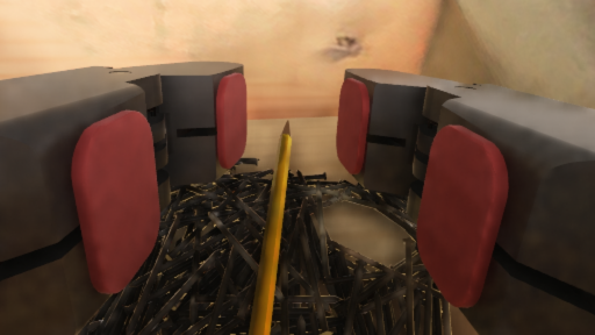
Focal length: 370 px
- Compute the norm of the vector from the yellow pencil near (263, 284) to the surface at (130, 151). Give it in centimetres. Reply in plain English.
- Somewhere around 6.6 cm.
- Less than 20 cm from the camera: is that where the yellow pencil near (263, 284) is?
- Yes.
- How far is the surface at (416, 197) from me, looking through this camera? Give it in centimetres. Reply in plain English.
- I'd say 11.4 cm.
